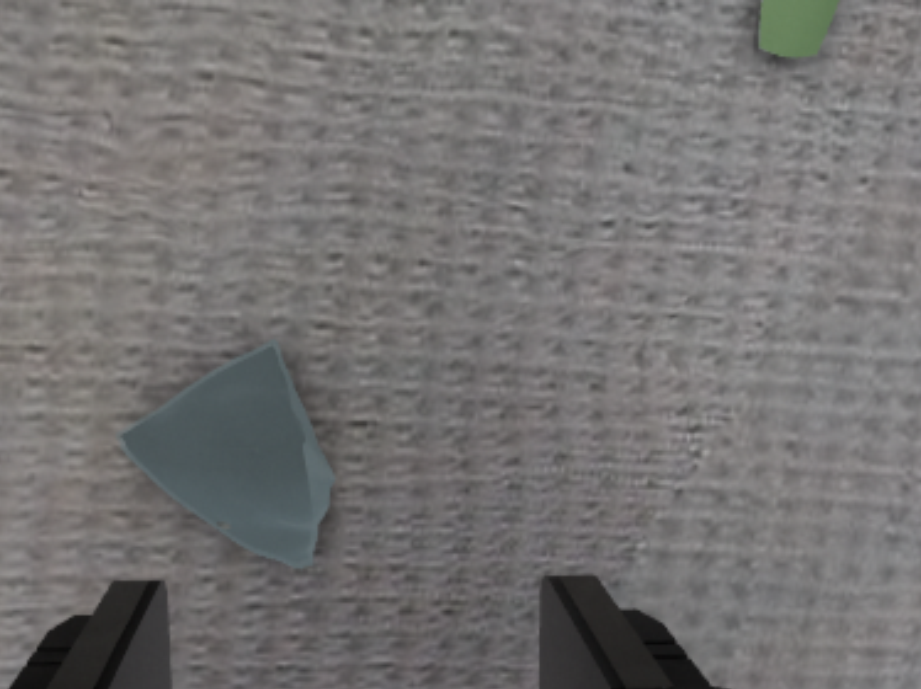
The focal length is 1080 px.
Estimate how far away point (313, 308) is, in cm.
26.7
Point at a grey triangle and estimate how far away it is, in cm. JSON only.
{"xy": [245, 483], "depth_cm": 24.4}
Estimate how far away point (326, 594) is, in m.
0.275
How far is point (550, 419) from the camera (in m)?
0.279
